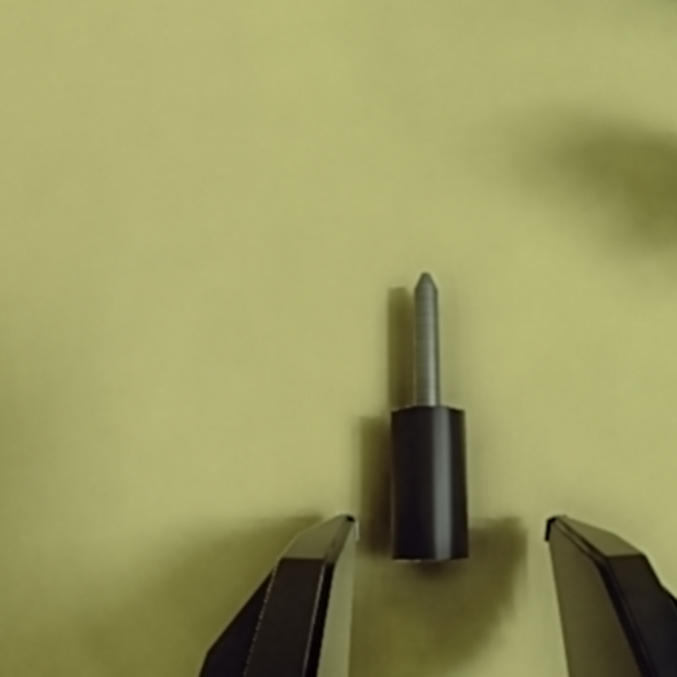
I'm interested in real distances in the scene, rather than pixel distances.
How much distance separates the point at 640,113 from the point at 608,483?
0.330 ft

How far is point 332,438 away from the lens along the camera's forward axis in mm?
117

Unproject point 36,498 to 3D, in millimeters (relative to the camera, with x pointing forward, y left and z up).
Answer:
(121, 72, -35)

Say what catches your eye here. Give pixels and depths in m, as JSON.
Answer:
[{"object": "pointed rod", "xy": [438, 482], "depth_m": 0.097}]

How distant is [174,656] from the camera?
0.106 meters

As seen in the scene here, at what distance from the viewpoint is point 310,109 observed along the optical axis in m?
0.146

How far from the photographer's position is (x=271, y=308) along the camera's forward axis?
12.8cm

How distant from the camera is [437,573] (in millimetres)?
105

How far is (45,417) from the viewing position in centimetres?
12.8

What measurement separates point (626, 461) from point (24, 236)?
0.162 meters

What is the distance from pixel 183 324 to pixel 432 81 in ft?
0.294

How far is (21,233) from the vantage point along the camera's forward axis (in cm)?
14.7

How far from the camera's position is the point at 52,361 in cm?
13.2

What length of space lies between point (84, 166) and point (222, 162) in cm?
4.3

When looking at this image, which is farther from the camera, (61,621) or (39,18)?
(39,18)

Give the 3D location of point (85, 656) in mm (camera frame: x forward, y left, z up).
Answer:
(108, 59, -68)

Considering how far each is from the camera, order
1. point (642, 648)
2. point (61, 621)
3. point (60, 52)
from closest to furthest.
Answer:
point (642, 648) < point (61, 621) < point (60, 52)
